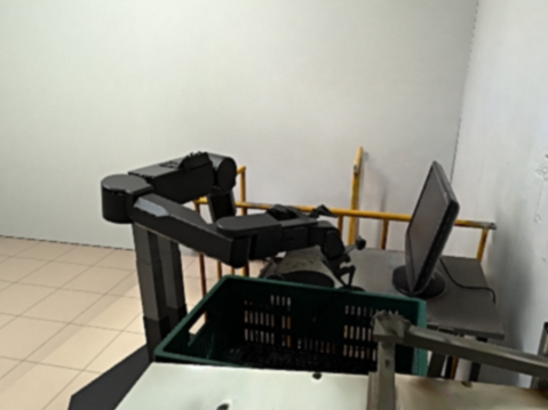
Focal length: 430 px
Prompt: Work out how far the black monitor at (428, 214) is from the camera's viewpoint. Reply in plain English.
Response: Its depth is about 4.4 ft.

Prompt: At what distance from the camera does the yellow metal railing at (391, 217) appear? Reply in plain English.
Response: That's 5.5 ft.

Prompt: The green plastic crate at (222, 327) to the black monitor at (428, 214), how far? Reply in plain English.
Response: My estimate is 2.4 ft.

